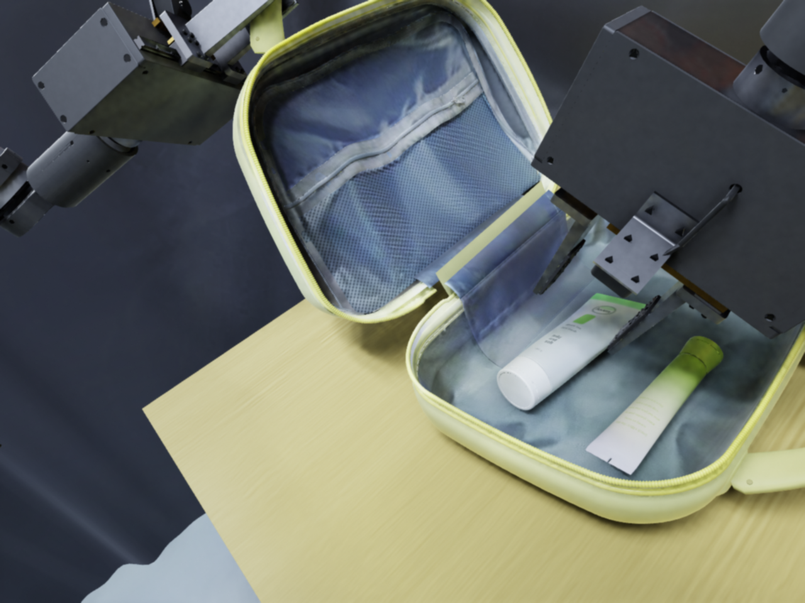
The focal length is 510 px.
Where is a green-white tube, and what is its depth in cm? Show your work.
Location: (685, 376)
Endpoints: (636, 398), (665, 427)
Span in the image = √((665 − 636)² + (427 − 398)²) = 41 px
Real span ≈ 2.9 cm
Depth = focal length × real span / span in the image = 510 × 2.9 / 41 = 36.1 cm
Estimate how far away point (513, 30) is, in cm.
83.1
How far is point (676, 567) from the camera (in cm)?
30.5
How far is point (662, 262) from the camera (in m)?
0.259
